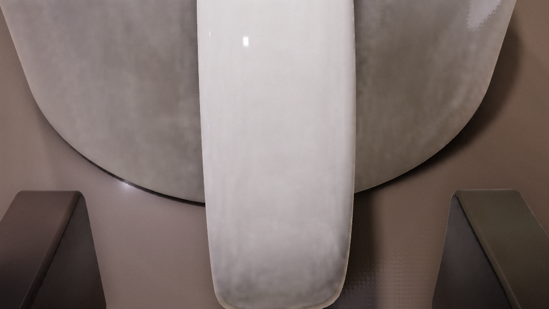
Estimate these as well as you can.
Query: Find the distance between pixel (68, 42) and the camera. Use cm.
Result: ~9.2 cm
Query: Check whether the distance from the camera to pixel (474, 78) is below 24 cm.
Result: Yes
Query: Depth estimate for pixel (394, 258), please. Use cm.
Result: ~10.5 cm
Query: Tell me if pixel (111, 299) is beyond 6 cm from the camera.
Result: Yes
